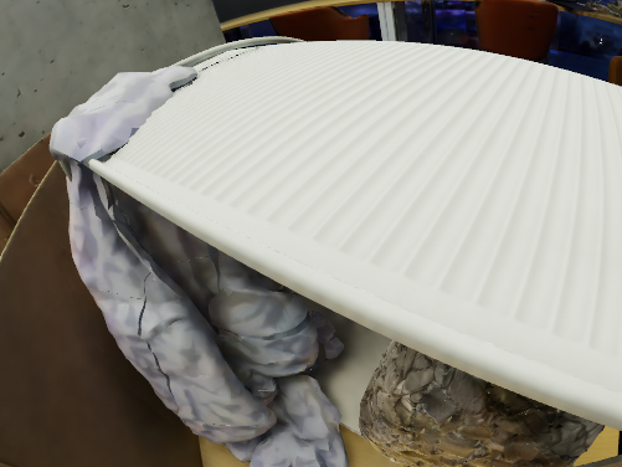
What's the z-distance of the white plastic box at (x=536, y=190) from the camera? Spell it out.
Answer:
six centimetres
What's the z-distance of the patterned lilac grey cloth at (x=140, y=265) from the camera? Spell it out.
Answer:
twenty centimetres
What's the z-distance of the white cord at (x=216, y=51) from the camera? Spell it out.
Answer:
twenty-one centimetres
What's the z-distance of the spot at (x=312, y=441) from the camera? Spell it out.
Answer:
twenty-six centimetres
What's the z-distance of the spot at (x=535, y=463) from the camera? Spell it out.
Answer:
nine centimetres
